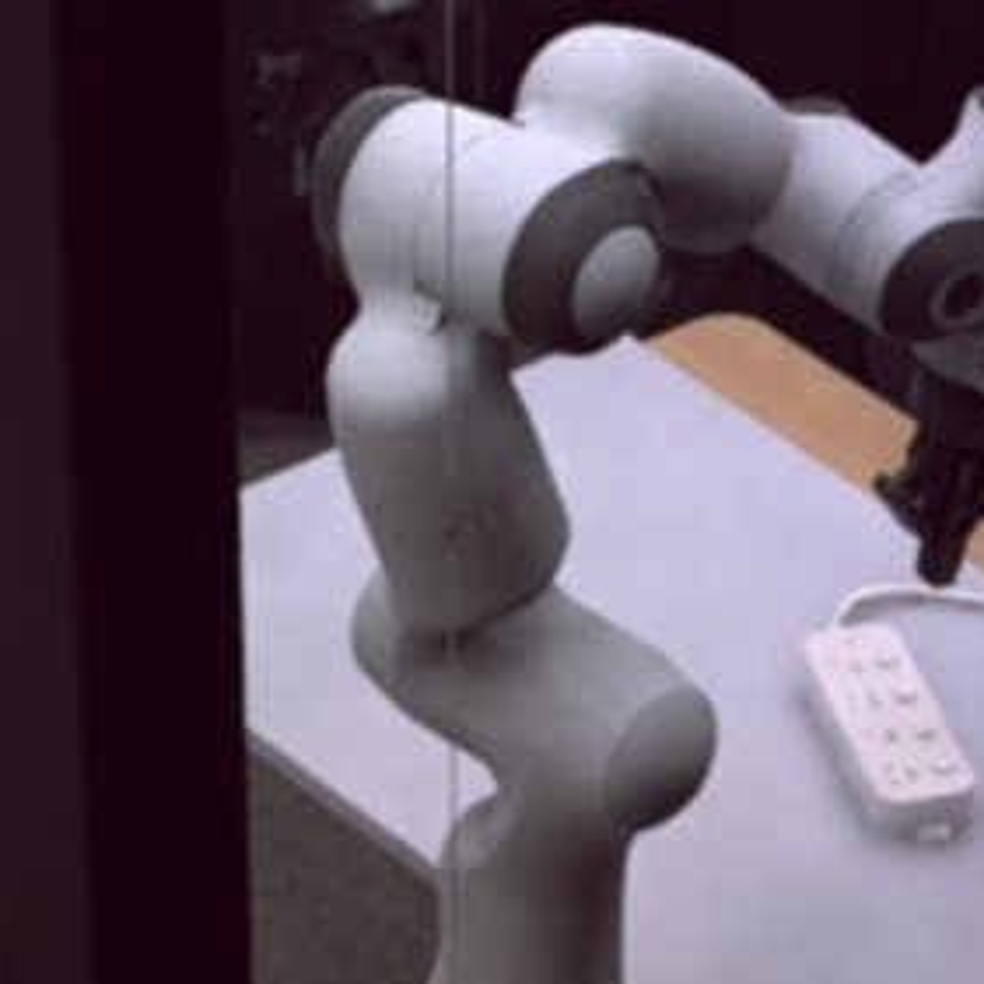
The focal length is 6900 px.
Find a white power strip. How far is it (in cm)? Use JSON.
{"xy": [919, 744], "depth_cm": 452.8}
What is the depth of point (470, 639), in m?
4.004
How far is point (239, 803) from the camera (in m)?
2.762
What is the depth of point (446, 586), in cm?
390.2
